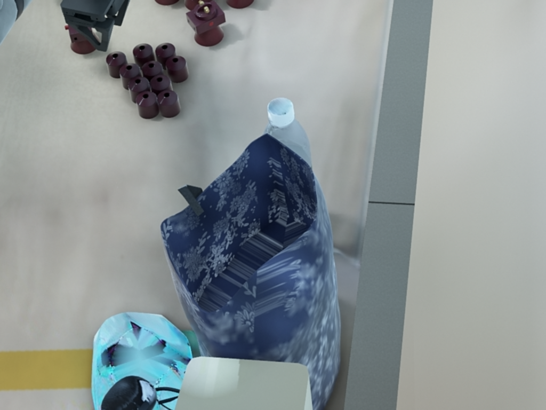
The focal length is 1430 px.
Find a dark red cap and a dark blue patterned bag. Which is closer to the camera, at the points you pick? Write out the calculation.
Dark red cap: at (164, 101), depth ~ 198.7 cm
Dark blue patterned bag: at (234, 258), depth ~ 167.5 cm
Compare the depths: 167.5 < 198.7
Closer to the camera: dark blue patterned bag
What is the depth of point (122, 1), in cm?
194.9
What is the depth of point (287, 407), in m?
1.46
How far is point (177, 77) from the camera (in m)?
2.04
